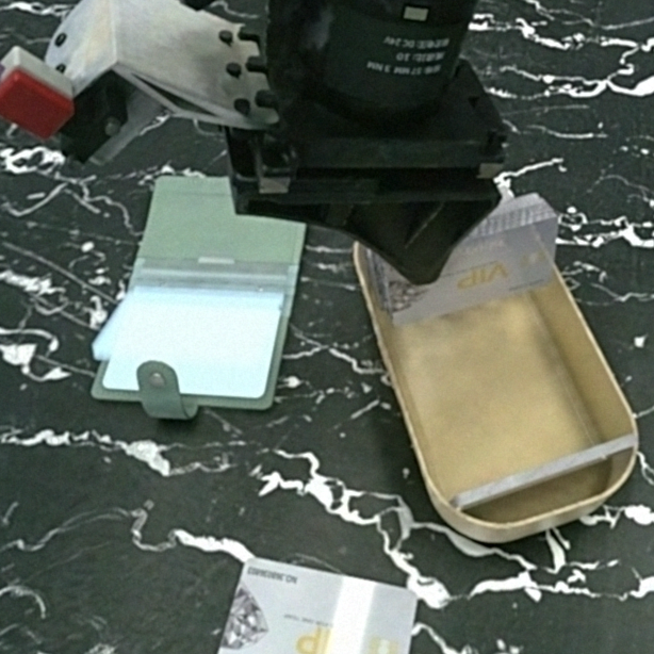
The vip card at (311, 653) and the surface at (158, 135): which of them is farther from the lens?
the surface at (158, 135)
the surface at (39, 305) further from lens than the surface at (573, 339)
yes
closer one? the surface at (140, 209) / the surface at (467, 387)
the surface at (467, 387)
